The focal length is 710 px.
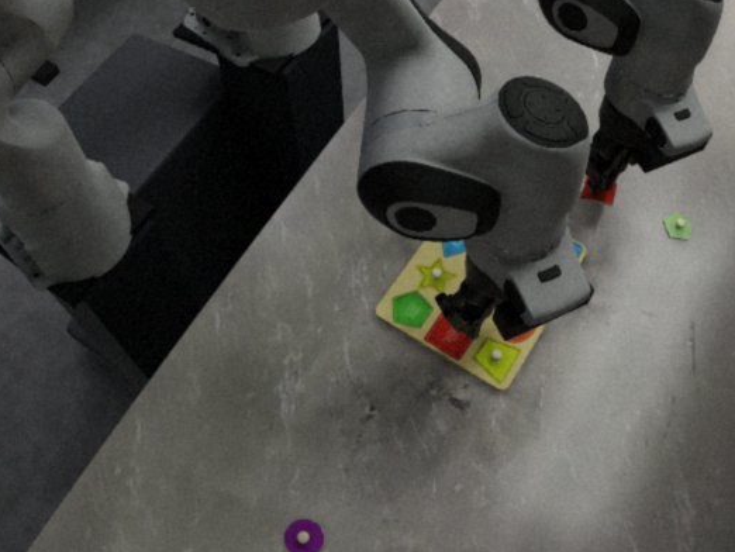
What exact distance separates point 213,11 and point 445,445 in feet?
1.76

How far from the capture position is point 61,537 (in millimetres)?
708

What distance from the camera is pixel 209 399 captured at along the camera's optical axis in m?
0.79

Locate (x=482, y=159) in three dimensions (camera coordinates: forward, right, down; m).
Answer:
(0.500, 0.082, -0.083)

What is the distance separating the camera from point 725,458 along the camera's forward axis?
746 millimetres

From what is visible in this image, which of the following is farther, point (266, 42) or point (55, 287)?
point (266, 42)

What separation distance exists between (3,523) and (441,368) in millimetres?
1175

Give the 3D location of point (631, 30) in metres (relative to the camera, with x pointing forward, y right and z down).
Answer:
(0.613, 0.251, -0.230)

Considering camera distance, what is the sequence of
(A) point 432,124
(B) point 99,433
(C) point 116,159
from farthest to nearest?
1. (B) point 99,433
2. (C) point 116,159
3. (A) point 432,124

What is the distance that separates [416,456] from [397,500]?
0.172 feet

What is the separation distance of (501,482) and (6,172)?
617mm

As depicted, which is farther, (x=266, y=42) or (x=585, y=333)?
(x=266, y=42)

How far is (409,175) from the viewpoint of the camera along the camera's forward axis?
0.51 metres

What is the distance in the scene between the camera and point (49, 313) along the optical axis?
1.65 metres

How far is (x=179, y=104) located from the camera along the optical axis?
3.714 ft

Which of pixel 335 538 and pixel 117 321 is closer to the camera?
pixel 335 538

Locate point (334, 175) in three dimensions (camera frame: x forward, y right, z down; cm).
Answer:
(93.0, -4.3, -13.3)

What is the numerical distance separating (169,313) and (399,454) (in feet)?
1.55

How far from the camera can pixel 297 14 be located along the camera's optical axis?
39.4 centimetres

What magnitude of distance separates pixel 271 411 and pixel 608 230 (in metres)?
0.48

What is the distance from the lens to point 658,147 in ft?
2.25

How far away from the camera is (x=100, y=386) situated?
155.7 centimetres

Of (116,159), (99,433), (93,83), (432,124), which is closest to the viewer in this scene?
(432,124)
